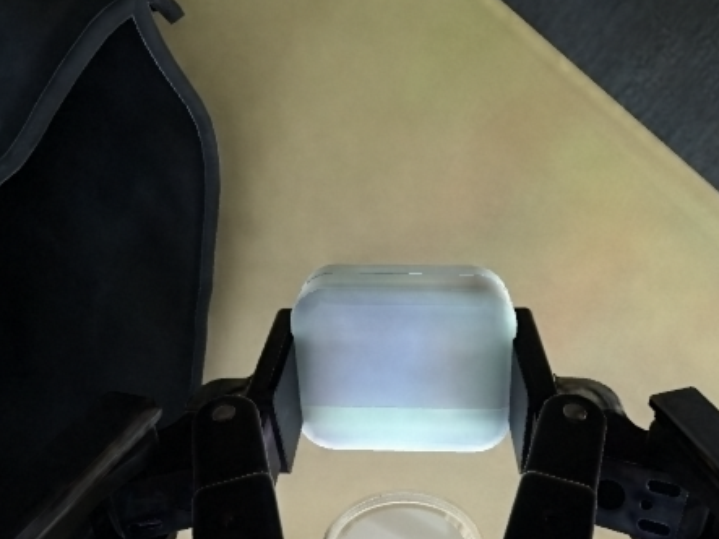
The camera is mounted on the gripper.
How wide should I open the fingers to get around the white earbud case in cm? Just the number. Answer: 5.0
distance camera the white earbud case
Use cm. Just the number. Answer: 13.7
